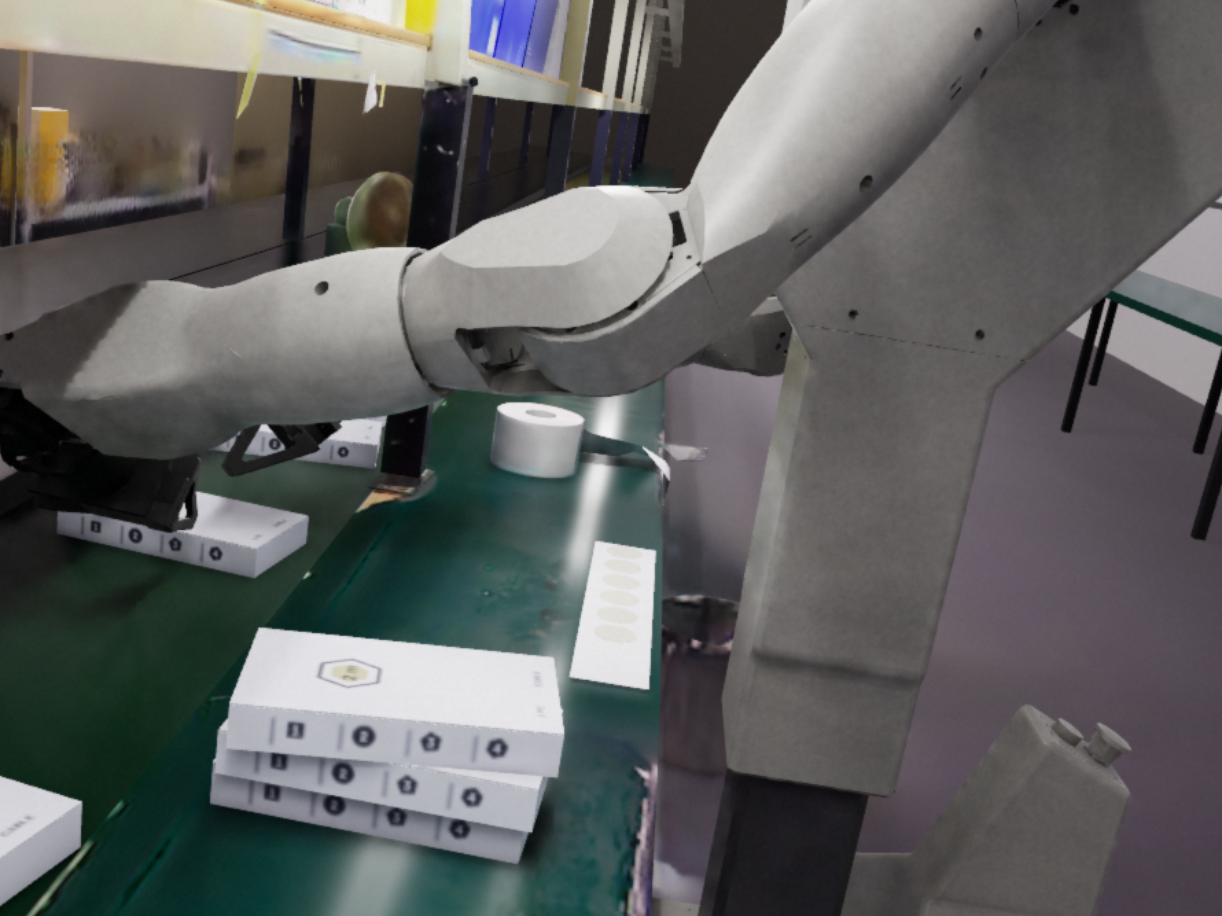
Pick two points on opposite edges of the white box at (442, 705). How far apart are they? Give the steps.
Real size ≈ 19.0 cm
Edges: (236, 687), (561, 716)
Size in pixels = √((561 − 236)² + (716 − 687)²) = 326 px
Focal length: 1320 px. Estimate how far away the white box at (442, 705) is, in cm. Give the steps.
Distance = focal length × real size ÷ size in pixels = 1320 × 19.0 ÷ 326 = 76.9 cm
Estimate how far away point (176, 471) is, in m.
1.064
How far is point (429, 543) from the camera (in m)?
1.308
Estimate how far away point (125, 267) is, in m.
2.534
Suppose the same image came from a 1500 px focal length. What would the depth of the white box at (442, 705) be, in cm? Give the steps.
Distance = focal length × real size ÷ size in pixels = 1500 × 19.0 ÷ 326 = 87.4 cm
